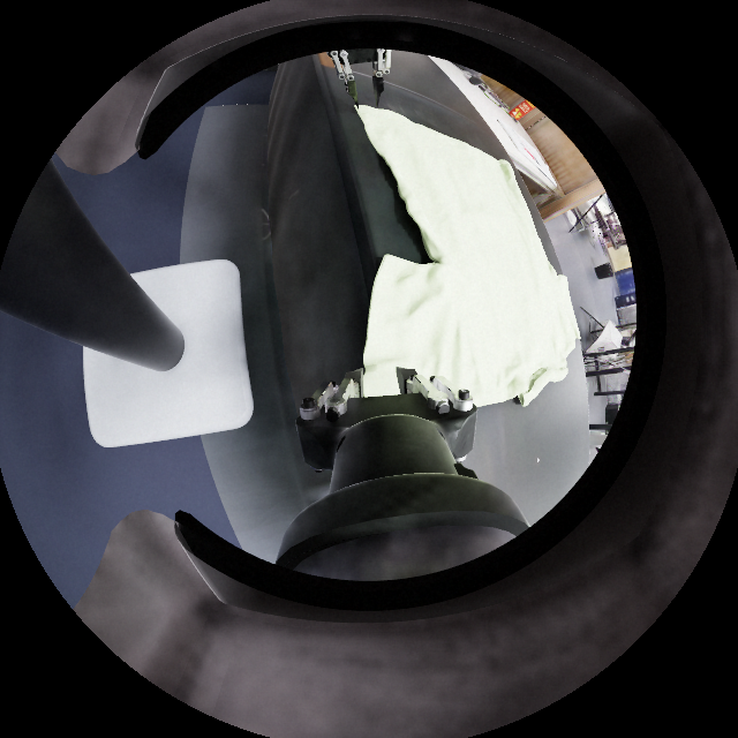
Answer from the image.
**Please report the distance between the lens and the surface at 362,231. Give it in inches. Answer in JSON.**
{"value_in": 11.4}

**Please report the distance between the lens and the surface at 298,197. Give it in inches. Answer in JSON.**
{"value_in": 20.3}

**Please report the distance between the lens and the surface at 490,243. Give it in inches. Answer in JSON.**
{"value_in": 15.1}

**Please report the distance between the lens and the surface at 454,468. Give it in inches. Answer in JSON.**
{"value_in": 3.0}

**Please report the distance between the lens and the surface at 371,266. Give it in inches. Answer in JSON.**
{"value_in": 11.2}

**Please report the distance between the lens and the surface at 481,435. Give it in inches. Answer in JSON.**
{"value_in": 12.6}

